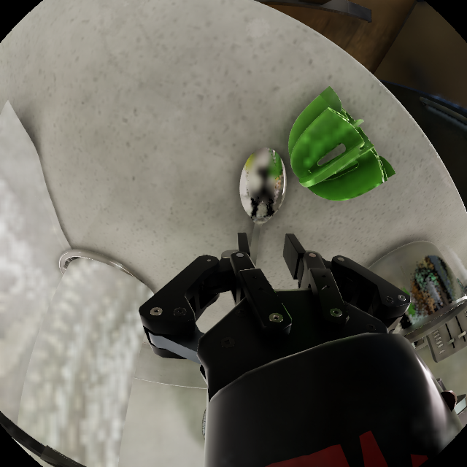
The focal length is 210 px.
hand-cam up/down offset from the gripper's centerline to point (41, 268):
down: 5.2cm
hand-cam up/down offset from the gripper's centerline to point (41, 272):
down: 5.8cm
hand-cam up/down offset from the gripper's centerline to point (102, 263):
down: 3.4cm
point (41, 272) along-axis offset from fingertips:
2.1cm
